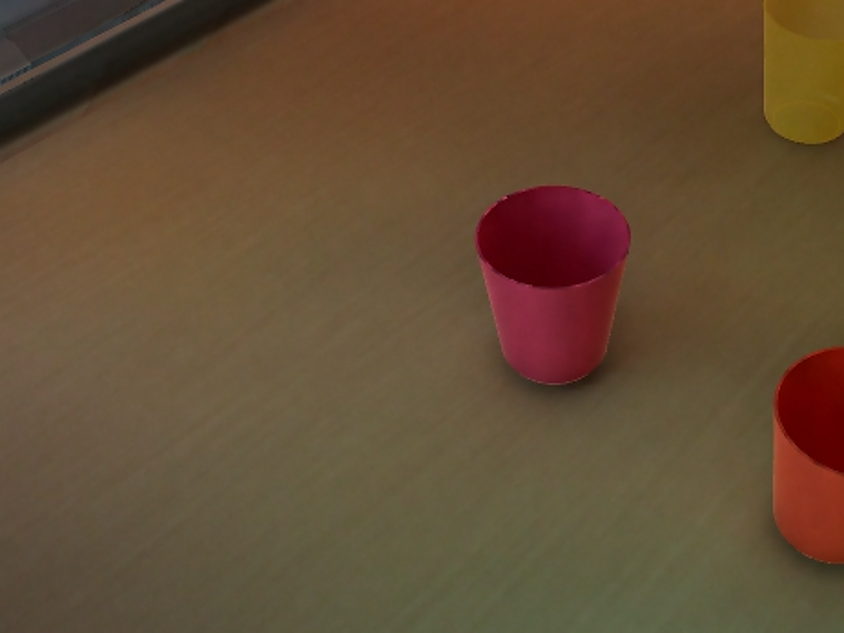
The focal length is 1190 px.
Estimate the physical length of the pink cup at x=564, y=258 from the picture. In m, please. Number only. 0.100
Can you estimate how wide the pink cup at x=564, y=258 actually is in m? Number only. 0.070
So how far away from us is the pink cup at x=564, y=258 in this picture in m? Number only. 0.640
